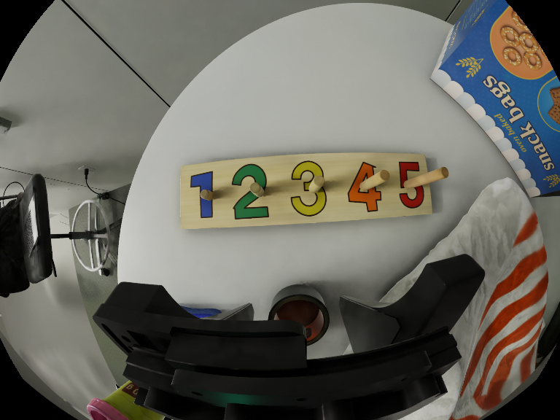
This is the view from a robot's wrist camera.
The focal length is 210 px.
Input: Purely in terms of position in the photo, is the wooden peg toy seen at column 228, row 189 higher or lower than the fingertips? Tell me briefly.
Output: In the photo, the wooden peg toy seen at column 228, row 189 appears higher than the fingertips.
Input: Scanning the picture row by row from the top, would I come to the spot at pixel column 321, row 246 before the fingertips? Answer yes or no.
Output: Yes.
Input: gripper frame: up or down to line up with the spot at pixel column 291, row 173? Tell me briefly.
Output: It's up.
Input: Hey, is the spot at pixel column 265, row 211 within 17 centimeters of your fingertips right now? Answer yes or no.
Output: yes
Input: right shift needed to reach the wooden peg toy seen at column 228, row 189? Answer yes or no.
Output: no
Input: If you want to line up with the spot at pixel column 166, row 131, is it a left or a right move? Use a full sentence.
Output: The lateral correction needed for the spot at pixel column 166, row 131 is to the left.
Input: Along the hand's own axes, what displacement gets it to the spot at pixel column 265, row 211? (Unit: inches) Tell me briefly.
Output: Move 0.9 inches left, 2.4 inches up and 1.5 inches forward.
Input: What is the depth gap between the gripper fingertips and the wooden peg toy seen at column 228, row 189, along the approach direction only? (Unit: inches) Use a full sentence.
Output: Along the gripper's pointing direction, the wooden peg toy seen at column 228, row 189 lies ahead of the fingertips by 1.9 inches.
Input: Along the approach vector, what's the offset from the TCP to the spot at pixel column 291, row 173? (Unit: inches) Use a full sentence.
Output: Measured along the approach axis, the fingertips are short of the spot at pixel column 291, row 173 by 2.0 inches.
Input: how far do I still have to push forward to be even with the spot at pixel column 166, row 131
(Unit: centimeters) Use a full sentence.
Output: The approach-axis offset between the TCP and the spot at pixel column 166, row 131 is 9.5 centimeters.
